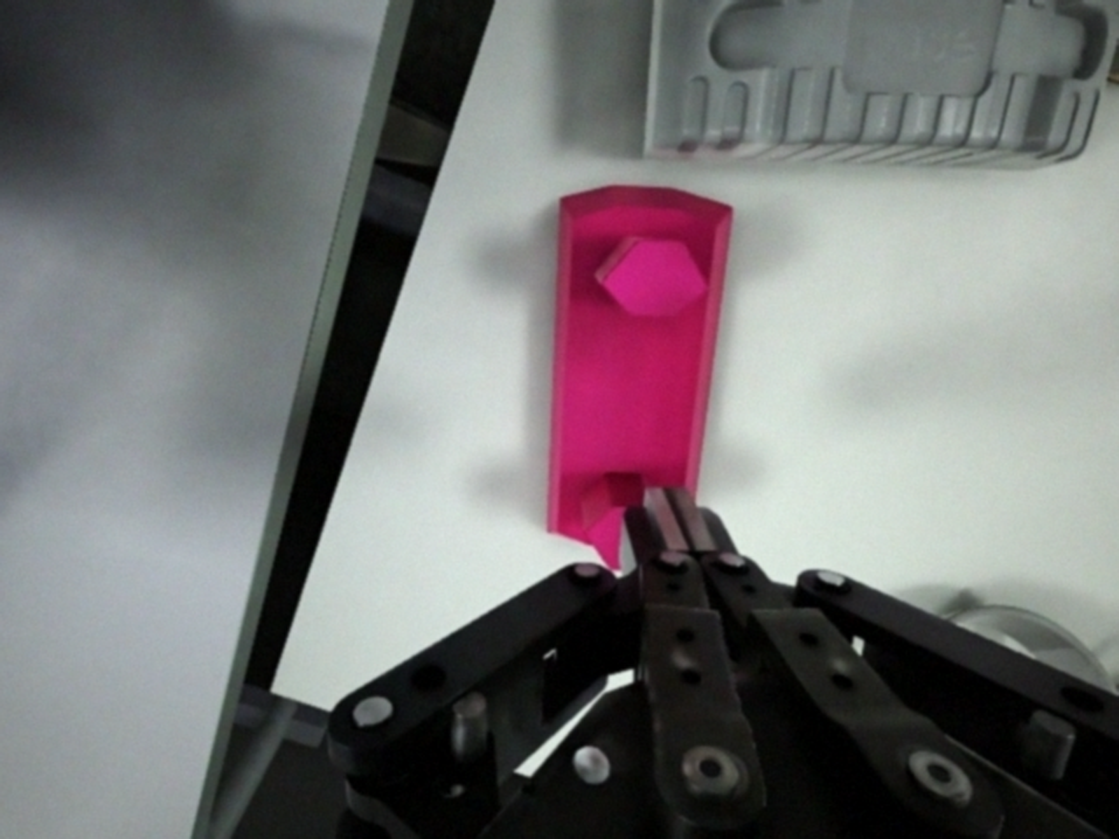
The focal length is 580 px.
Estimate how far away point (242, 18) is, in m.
0.190
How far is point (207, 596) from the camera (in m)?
0.257
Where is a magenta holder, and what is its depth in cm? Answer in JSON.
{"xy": [644, 308], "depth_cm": 18.8}
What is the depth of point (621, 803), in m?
0.071
